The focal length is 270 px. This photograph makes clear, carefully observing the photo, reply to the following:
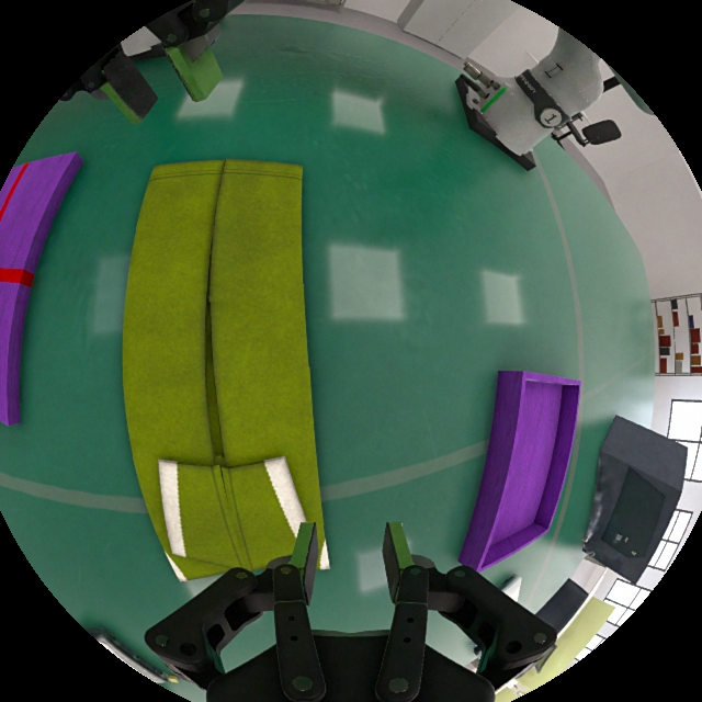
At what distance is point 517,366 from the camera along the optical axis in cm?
31.0

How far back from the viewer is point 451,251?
0.903 feet

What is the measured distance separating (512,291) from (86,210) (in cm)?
51.8

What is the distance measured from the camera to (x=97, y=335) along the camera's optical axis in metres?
0.152

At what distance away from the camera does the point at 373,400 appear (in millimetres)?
235

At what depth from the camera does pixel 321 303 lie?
0.222 metres

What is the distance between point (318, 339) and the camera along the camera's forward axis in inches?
8.66

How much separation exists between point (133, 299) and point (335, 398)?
7.48 inches

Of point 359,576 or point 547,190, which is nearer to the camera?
point 359,576

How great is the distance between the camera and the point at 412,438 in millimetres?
248

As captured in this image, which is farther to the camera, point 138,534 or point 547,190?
point 547,190

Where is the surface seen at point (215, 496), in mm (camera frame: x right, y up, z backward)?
(-108, -116, -171)

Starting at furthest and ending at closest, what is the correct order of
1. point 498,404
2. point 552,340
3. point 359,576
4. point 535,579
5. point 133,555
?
point 535,579
point 552,340
point 498,404
point 359,576
point 133,555

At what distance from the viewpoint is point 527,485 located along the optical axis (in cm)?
31.7

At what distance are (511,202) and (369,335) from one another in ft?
1.163

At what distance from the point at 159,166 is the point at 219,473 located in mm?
282

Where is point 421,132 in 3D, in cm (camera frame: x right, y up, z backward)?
(10.0, 31.0, -27.8)
